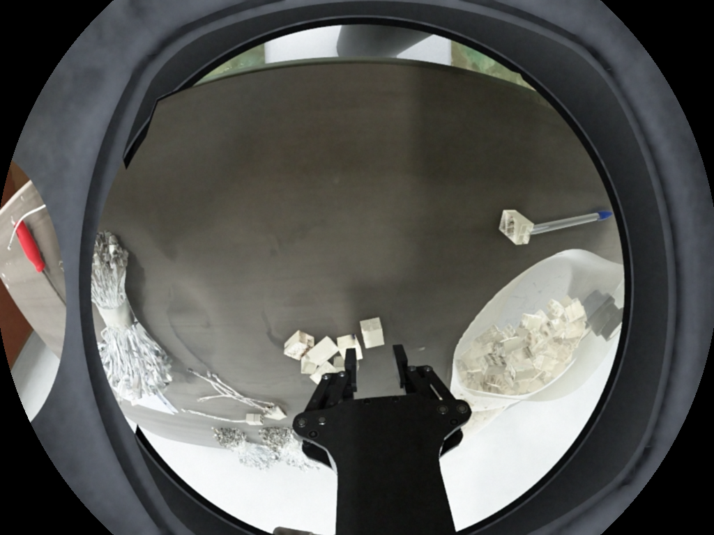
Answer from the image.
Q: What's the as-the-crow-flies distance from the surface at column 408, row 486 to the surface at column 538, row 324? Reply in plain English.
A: Somewhere around 26.3 cm.
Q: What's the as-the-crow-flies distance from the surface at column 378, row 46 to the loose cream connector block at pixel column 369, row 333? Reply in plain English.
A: Somewhere around 38.7 cm.
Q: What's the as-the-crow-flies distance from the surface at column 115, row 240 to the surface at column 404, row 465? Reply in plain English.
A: Somewhere around 23.9 cm.
